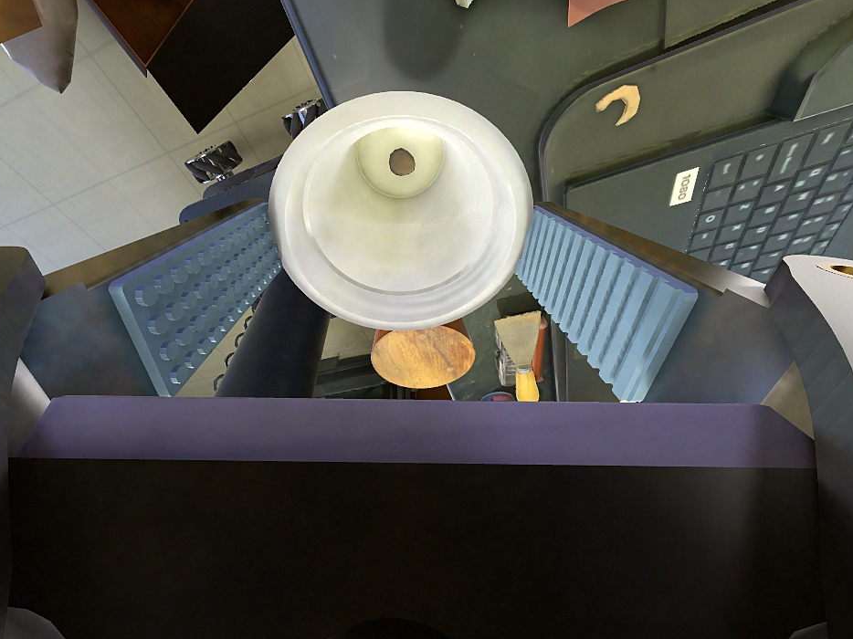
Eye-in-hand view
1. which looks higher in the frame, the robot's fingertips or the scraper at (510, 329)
the robot's fingertips
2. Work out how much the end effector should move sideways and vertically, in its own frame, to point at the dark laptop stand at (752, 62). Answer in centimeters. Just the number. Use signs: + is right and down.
21.8, -6.8
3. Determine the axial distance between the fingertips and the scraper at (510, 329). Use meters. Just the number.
0.181
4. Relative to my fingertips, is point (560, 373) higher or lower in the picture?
lower
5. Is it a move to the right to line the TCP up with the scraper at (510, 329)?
yes
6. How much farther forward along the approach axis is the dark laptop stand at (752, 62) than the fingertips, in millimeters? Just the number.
134
